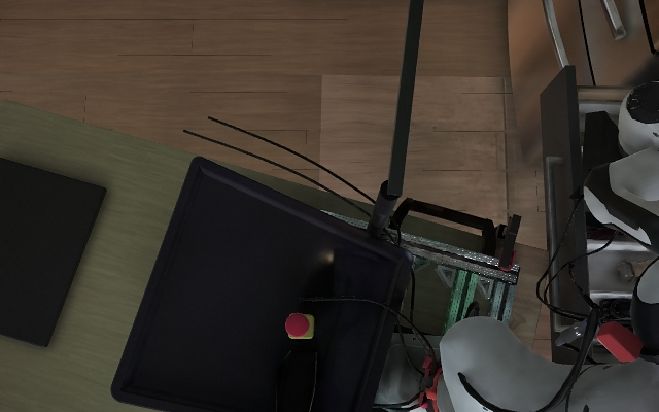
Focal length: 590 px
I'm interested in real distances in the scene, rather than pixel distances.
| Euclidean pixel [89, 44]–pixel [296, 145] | 83 centimeters |
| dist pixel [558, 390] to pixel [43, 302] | 98 centimeters |
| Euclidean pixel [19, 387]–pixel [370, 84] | 139 centimeters |
